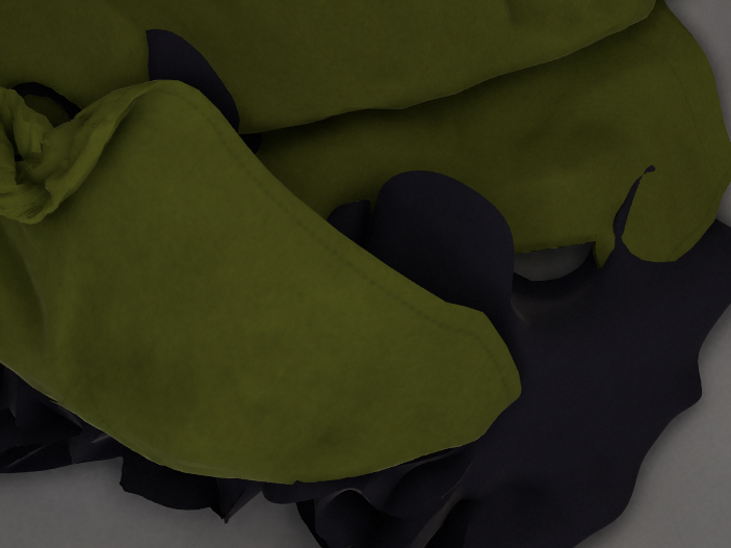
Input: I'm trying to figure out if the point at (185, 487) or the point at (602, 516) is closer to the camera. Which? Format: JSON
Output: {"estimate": "point at (185, 487)"}
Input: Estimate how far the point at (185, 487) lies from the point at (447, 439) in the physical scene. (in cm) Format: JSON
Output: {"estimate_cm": 11.2}
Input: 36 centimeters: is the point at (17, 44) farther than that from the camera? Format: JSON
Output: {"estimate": true}
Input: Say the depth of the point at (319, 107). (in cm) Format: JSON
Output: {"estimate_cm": 56.6}
